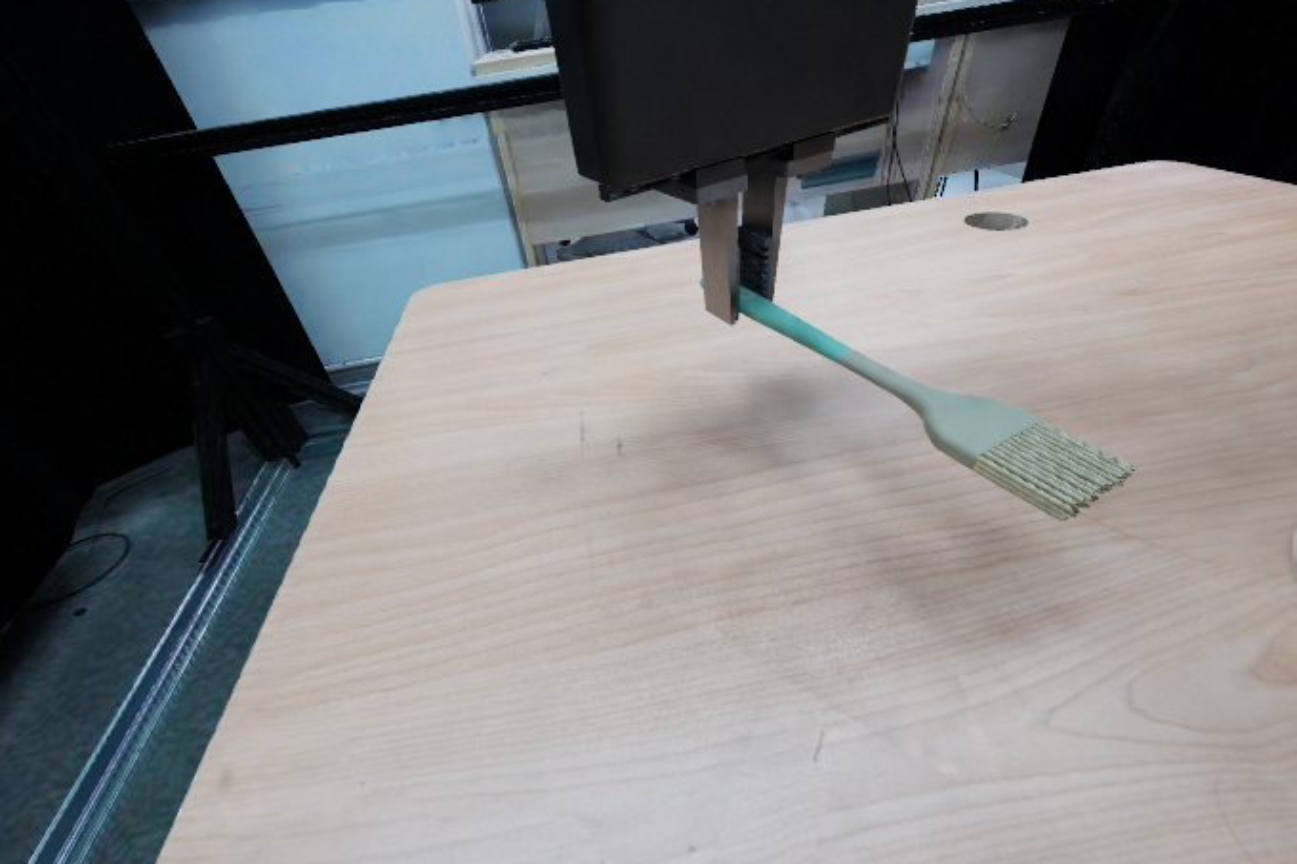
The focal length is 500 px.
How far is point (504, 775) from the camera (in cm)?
16.2
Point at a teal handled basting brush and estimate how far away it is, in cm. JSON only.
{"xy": [967, 422], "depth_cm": 16.6}
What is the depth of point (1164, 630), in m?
0.172
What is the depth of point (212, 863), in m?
0.154
